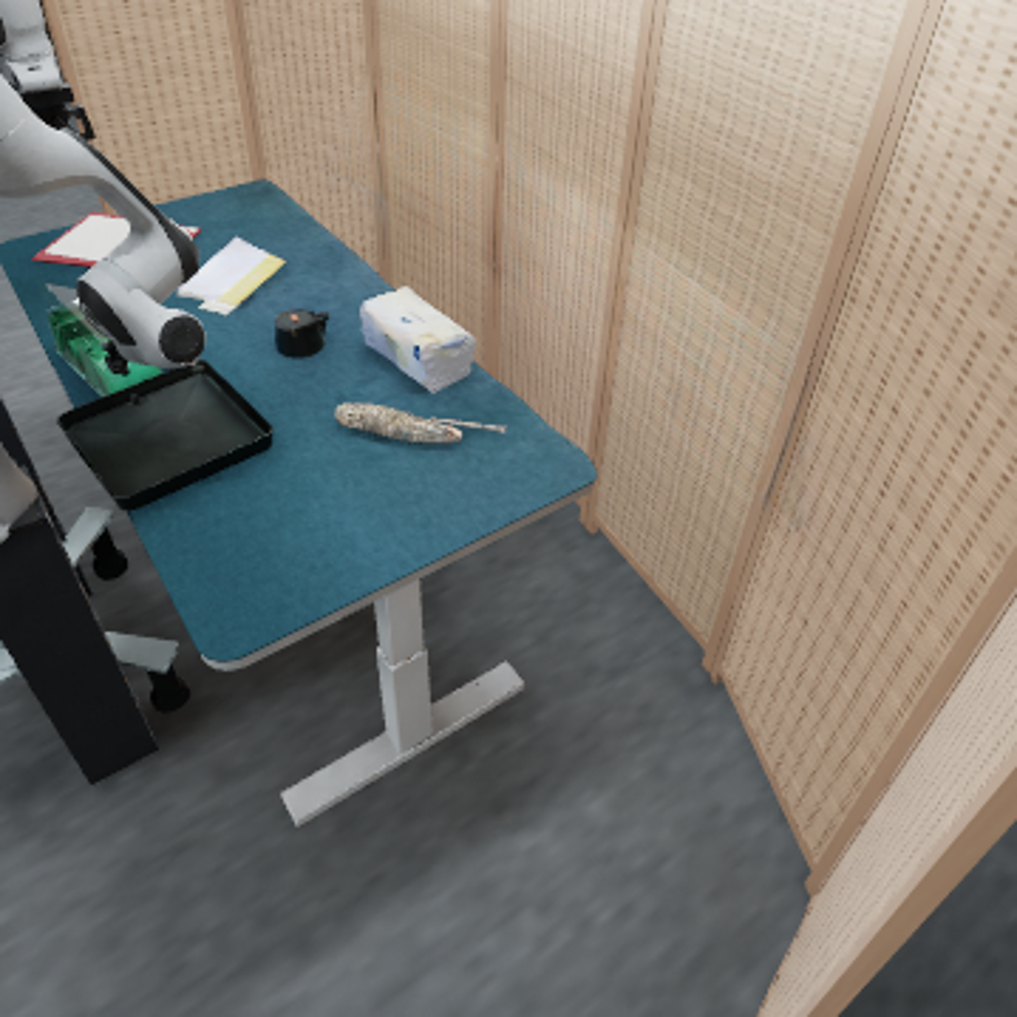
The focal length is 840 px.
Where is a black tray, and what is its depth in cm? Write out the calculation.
Location: (179, 423)
Endpoints: (88, 466), (243, 396)
Apparent size = √((243 - 88)² + (466 - 396)²) = 170 px
Physical size ≈ 27.6 cm
Distance from the camera = focal length · physical size / apparent size = 840 · 27.6 / 170 = 136.4 cm
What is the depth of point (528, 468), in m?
1.403
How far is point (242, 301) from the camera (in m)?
1.776
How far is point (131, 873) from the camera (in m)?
1.595
